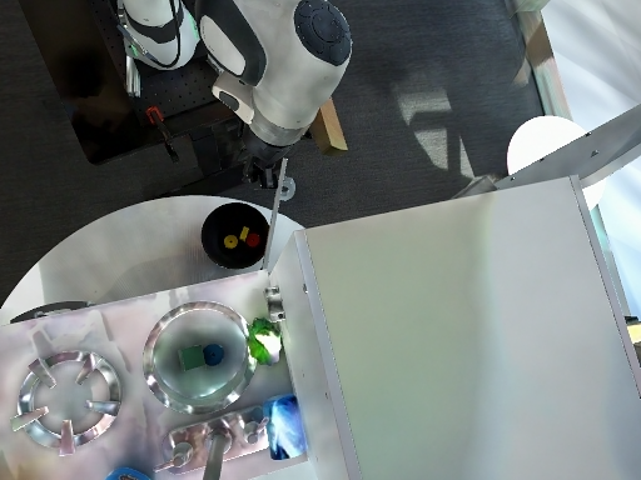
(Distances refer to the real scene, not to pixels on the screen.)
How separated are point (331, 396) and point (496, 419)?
0.422 feet

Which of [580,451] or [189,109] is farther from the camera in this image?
[189,109]

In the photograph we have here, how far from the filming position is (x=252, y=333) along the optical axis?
640 millimetres

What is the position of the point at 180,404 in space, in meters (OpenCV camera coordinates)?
(-0.206, 0.243, 0.632)

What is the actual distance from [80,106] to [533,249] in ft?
3.501

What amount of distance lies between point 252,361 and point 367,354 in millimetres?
385

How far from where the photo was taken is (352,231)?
330 mm

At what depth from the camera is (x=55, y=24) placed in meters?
1.055

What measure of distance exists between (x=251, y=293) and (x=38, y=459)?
0.367 metres

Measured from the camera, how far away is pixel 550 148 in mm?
1797

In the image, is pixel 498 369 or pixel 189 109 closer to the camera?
pixel 498 369

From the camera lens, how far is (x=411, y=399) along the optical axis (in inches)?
12.42

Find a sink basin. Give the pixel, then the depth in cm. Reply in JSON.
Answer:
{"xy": [215, 325], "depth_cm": 70.7}

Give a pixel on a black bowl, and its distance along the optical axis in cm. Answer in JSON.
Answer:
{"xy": [214, 224], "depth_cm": 111.5}

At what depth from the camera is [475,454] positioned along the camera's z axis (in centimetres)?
31.6

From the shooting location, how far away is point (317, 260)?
0.322 metres

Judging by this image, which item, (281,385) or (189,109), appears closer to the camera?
(281,385)

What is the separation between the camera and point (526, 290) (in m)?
0.346

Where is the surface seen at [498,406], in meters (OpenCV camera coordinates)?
(0.136, 0.127, 0.325)

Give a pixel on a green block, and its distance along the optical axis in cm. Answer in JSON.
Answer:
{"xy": [189, 354], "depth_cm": 67.1}
